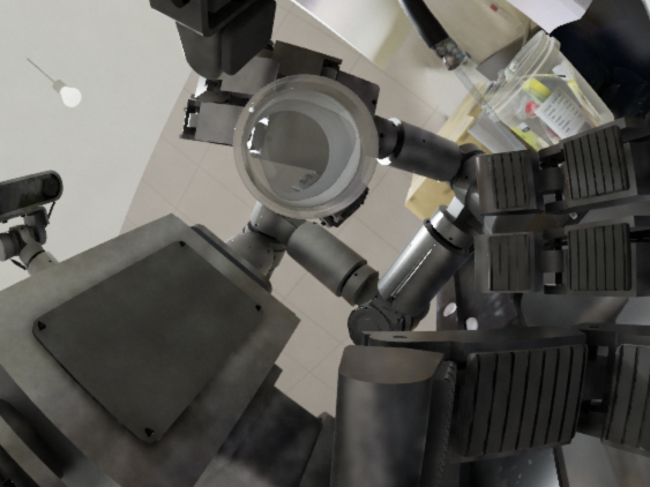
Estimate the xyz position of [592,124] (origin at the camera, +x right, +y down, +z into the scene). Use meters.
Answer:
(0.432, -0.185, 0.492)

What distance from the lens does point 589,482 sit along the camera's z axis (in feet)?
0.823

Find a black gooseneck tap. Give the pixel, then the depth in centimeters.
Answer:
[454, 55], 24.7 centimeters

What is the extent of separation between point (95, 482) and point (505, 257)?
0.986 feet

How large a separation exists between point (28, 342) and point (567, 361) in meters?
0.322

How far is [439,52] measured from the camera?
252 mm

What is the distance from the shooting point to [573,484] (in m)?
0.238

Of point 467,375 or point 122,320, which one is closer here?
point 467,375

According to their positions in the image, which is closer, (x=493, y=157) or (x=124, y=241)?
(x=493, y=157)

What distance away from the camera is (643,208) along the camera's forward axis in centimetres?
44.4

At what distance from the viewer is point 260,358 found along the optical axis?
1.266 feet

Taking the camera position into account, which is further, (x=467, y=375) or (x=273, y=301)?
(x=273, y=301)

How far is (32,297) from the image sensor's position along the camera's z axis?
0.255 meters

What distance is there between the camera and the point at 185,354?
321 mm

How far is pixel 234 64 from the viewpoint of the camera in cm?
9.0

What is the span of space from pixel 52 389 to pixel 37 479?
0.070 meters

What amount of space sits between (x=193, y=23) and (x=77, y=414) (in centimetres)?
26.8

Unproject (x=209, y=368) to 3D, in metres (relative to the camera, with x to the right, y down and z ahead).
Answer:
(-0.104, 0.115, 0.327)
